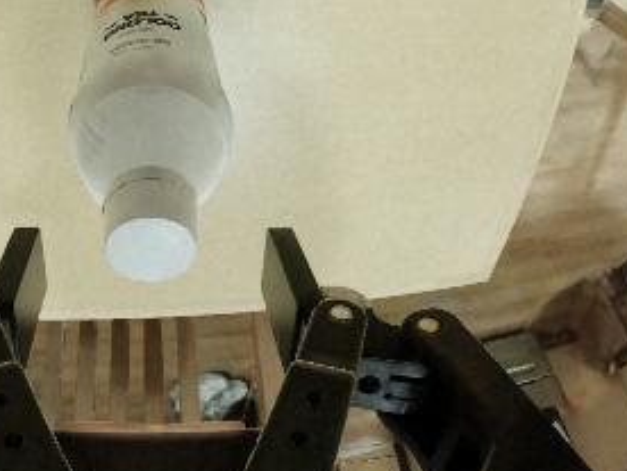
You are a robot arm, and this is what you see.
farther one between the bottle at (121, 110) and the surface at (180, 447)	bottle at (121, 110)
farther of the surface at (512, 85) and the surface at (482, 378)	surface at (512, 85)
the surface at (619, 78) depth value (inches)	59.1
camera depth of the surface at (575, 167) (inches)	67.4
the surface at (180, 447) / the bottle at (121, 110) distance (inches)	5.1
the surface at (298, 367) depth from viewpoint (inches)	3.6
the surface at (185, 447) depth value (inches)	3.2
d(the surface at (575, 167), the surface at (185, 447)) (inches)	74.4
